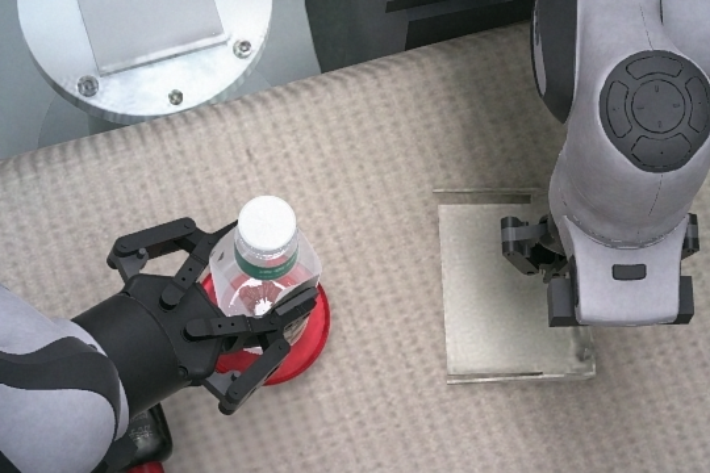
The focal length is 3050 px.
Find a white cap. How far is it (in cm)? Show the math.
Pixel: (275, 221)
Edge pixels: (266, 196), (266, 256)
Span in the image = 256 − 196 = 60 px
Real span ≈ 3.8 cm
Depth = focal length × real span ÷ span in the image = 3050 × 3.8 ÷ 60 = 193.2 cm
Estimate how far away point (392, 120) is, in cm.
219.2
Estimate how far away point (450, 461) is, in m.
2.120
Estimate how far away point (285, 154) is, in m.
2.180
